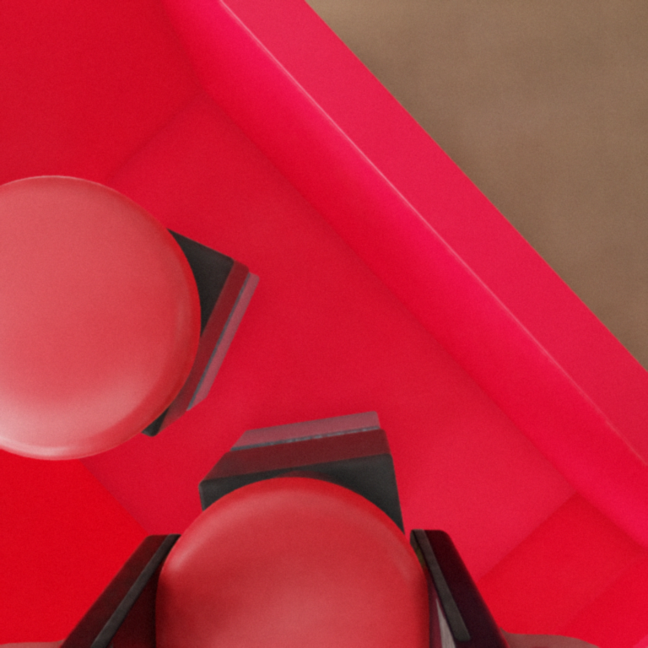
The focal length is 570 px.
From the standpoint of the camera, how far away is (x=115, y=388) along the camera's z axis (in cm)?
7.7

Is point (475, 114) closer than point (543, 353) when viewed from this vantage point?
No

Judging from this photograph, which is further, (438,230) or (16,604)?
(16,604)

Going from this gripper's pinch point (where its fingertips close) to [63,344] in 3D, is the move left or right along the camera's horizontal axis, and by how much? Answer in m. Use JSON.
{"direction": "left", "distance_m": 0.030}

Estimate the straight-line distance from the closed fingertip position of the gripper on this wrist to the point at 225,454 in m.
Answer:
0.037

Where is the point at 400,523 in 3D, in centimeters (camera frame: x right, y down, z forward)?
(1.4, 3.7, 10.5)

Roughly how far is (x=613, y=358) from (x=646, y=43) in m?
0.116

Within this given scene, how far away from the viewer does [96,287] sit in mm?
76

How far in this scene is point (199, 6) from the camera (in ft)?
0.284

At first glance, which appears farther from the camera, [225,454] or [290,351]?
[290,351]

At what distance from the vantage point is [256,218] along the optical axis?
0.148 metres

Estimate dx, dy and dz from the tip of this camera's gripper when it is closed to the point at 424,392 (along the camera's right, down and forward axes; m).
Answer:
(0.031, -0.027, 0.051)

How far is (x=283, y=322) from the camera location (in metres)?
0.148

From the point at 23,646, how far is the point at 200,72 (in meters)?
0.115

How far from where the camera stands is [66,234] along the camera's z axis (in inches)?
3.01

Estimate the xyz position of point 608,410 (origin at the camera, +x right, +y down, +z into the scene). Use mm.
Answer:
(38, 12, 77)

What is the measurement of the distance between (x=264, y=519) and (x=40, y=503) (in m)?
0.074

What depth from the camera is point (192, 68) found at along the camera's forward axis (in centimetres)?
13.5

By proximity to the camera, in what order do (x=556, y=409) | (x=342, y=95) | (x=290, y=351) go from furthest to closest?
1. (x=290, y=351)
2. (x=556, y=409)
3. (x=342, y=95)

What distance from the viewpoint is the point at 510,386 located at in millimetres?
115

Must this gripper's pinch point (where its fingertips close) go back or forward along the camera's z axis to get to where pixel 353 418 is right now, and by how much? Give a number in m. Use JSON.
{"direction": "forward", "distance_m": 0.044}

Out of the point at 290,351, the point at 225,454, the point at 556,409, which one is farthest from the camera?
the point at 290,351

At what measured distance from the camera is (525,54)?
0.150 meters

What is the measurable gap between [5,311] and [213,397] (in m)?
0.077

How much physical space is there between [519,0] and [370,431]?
11.8cm

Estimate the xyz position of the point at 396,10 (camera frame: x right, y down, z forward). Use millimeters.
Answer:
(19, -82, 150)

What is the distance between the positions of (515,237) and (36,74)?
8.4cm
